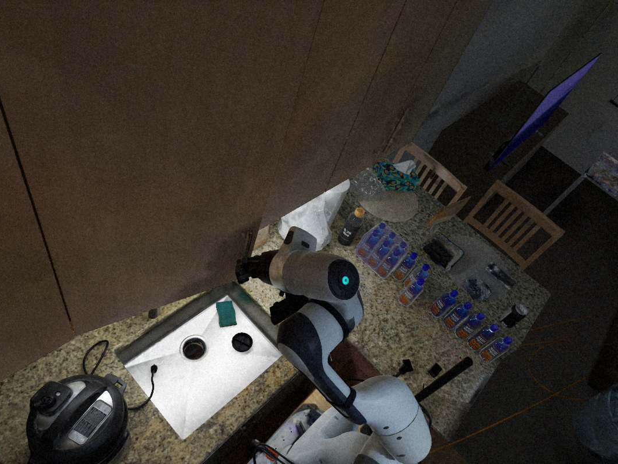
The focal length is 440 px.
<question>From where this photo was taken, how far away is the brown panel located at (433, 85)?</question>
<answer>Approximately 1.48 m</answer>
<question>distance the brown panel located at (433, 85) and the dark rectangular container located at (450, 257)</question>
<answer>Approximately 0.84 m</answer>
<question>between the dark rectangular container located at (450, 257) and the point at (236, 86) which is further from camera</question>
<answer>The dark rectangular container located at (450, 257)</answer>
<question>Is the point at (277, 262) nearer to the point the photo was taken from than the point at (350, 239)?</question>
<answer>Yes</answer>
